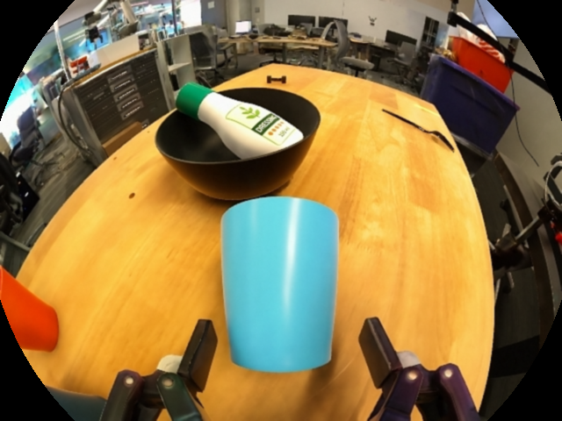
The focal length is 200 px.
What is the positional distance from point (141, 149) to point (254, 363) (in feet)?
1.105

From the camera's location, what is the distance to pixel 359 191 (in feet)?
0.693

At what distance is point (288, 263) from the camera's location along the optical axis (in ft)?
0.288

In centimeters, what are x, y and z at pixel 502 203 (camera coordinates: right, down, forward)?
(115.9, -3.4, 60.1)

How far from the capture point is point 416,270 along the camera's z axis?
0.499 feet

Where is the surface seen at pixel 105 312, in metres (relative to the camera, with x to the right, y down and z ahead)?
(-0.159, 0.093, 0.119)

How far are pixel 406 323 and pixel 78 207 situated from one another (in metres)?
0.415

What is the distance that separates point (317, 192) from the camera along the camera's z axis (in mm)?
209

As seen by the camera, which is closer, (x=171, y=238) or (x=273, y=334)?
(x=273, y=334)

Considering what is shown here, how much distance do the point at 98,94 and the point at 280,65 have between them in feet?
3.759

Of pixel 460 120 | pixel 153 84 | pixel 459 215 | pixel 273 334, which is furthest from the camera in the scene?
pixel 153 84

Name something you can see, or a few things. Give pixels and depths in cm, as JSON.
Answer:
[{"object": "light blue cup", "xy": [299, 233], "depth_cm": 9.4}]

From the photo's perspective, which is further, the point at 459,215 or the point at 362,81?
the point at 362,81

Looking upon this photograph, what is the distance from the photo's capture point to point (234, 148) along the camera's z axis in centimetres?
18.2

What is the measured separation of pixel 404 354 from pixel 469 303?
0.141 m

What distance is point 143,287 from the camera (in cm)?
14.0

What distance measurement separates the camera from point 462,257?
0.156 metres

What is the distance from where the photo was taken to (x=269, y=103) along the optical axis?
0.246 metres
